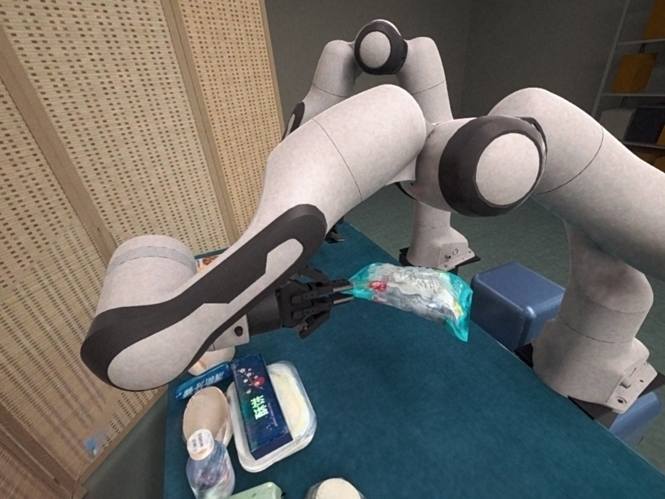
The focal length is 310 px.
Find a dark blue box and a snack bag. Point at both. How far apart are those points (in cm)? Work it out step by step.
Dark blue box: at (253, 379), depth ≈ 54.8 cm
Snack bag: at (455, 301), depth ≈ 50.6 cm
Difference in the image plane ≈ 37.2 cm
Depth difference = 54.8 − 50.6 = 4.2 cm
Total distance = √(difference in the image plane² + depth difference²) = √(37.2² + 4.2²) = 37.4 cm
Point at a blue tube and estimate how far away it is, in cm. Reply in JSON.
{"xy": [208, 379], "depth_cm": 65.5}
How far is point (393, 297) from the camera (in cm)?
50.2
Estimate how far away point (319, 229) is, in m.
0.306
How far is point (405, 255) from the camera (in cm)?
106.7
